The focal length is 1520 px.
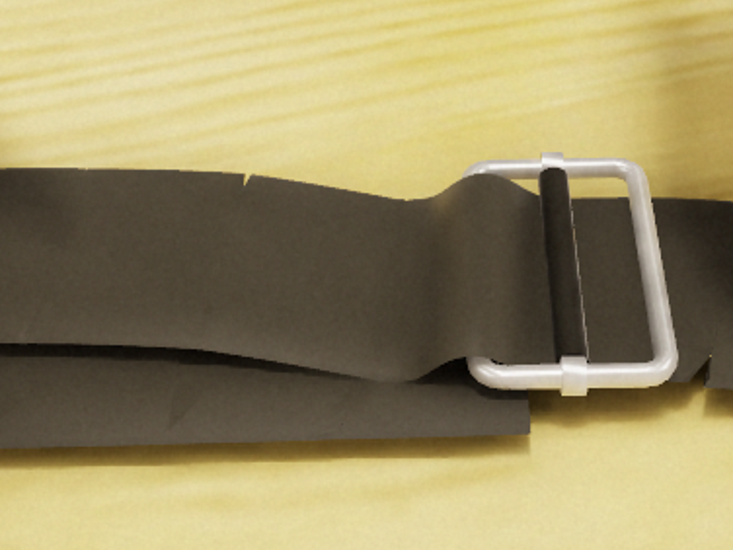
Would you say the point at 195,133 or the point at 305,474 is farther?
the point at 195,133

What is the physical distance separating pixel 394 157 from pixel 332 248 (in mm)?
30

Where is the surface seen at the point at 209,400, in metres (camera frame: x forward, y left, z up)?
(0.205, 0.021, -0.017)

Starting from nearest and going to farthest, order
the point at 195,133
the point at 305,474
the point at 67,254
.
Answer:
the point at 305,474, the point at 67,254, the point at 195,133

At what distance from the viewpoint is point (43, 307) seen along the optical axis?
0.702 feet

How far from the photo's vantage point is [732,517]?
193mm

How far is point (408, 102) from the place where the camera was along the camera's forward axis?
25.6cm

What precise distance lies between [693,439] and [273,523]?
5.7 centimetres

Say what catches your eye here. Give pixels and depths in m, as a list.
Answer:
- silver sliding buckle (576,352): 0.201 m

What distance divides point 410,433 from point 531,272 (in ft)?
0.104

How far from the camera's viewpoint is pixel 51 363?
21.0 centimetres

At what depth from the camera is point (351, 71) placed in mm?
262

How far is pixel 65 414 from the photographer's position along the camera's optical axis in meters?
0.204

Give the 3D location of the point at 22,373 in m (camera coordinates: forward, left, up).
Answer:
(0.209, 0.047, -0.013)

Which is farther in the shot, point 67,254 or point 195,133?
point 195,133

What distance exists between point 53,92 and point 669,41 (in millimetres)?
107

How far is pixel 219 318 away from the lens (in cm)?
21.1

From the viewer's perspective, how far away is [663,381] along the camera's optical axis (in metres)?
0.201
